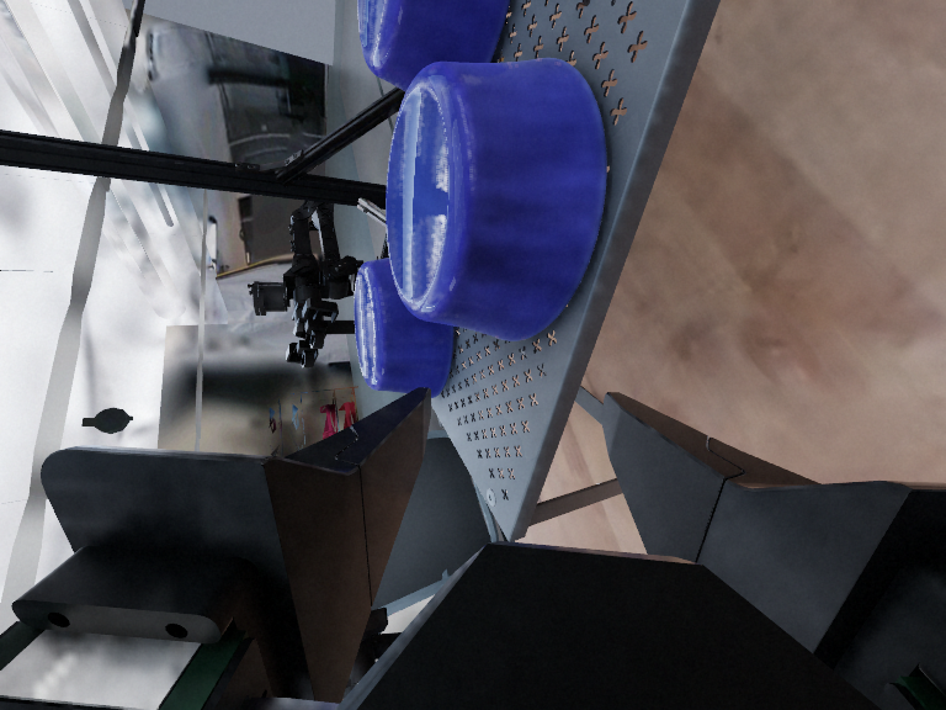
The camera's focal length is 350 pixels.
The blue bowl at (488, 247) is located five centimetres from the end effector's fingertips.
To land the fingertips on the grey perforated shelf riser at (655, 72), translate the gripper four centimetres to the right, nine centimetres up and two centimetres forward.
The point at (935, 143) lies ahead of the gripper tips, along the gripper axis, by seven centimetres.
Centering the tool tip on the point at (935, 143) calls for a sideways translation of seventeen centimetres to the right.
